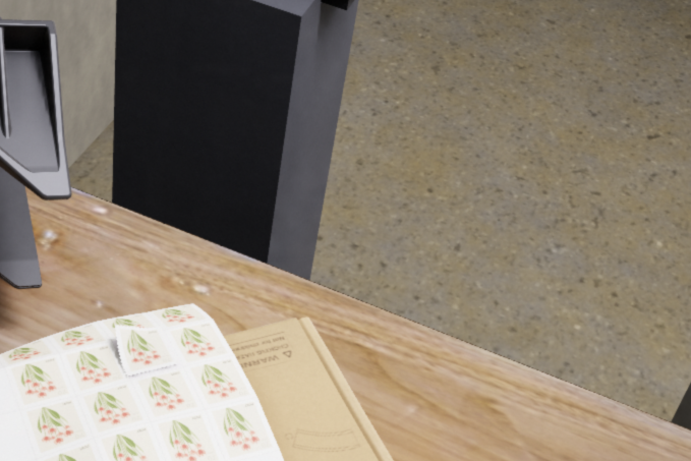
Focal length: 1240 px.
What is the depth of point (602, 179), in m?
2.138
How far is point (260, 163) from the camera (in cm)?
93.6
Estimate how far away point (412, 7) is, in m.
2.456
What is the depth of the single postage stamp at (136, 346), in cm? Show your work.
Physical span ≈ 2.1 cm
Edges: (119, 351), (166, 339)
Span in the image = √((166 - 119)² + (351 - 339)²) = 49 px
Distance from the camera = focal length × physical span / span in the image = 1240 × 2.1 / 49 = 53.1 cm
